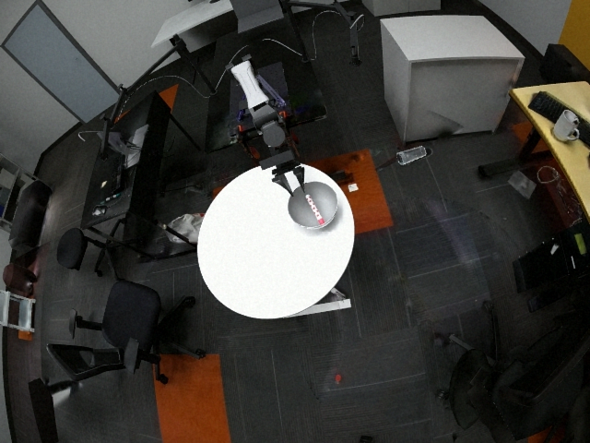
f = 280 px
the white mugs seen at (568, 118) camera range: 0.722 meters
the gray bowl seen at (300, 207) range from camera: 0.977 meters
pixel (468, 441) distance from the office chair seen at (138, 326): 1.988 meters
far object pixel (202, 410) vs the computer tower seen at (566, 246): Pixel (202, 410)
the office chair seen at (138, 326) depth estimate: 1.287 meters
